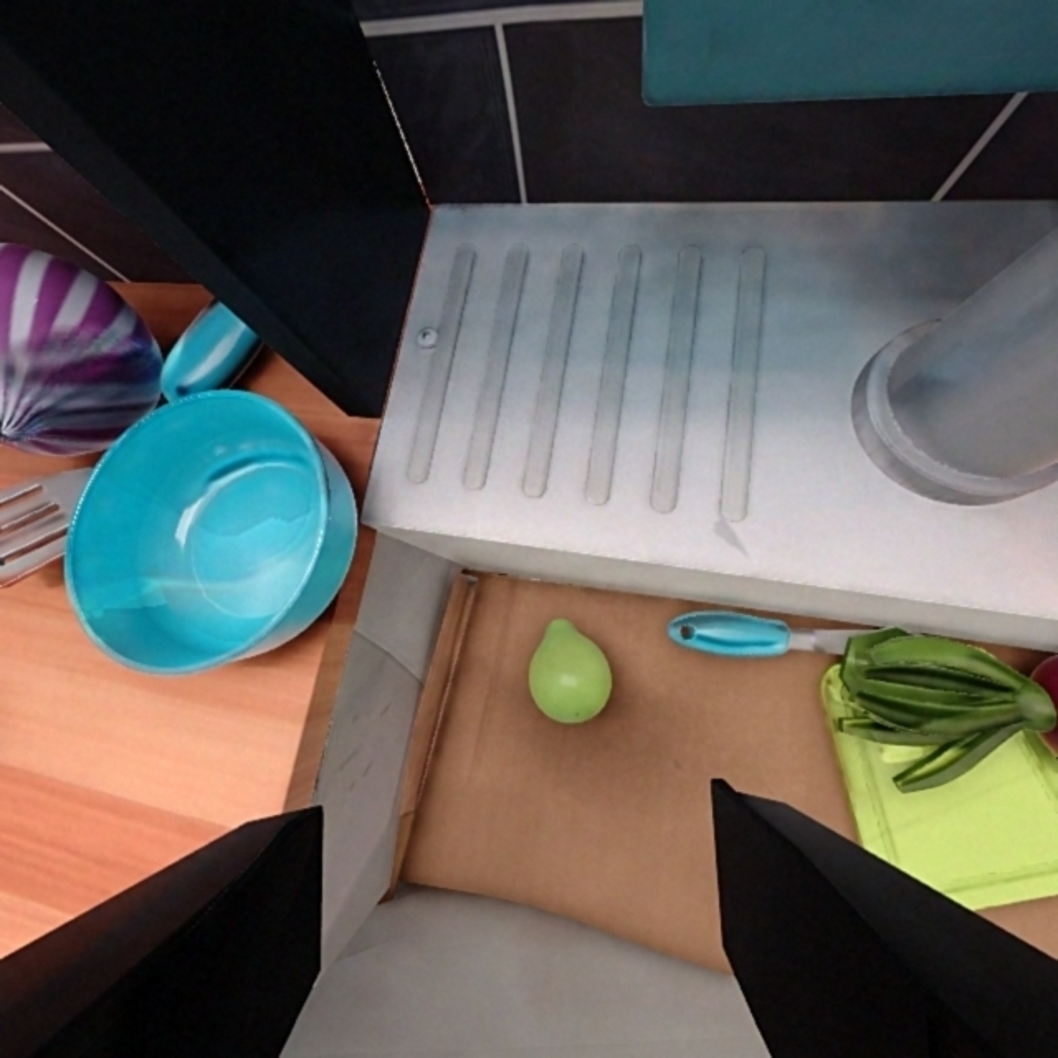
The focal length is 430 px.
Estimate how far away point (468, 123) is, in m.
0.124
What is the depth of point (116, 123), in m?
0.059
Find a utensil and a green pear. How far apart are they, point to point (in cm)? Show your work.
Utensil: at (733, 629), depth: about 18.7 cm
Green pear: at (576, 678), depth: about 17.8 cm
Difference across the image: about 7.2 cm
Depth difference = 18.7 - 17.8 = 0.9 cm
Total distance = sqrt(difference across the image^2 + depth difference^2) = sqrt(7.2^2 + 0.9^2) = 7.3 cm
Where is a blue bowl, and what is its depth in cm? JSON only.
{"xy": [182, 519], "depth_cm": 13.4}
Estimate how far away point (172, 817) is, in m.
0.118
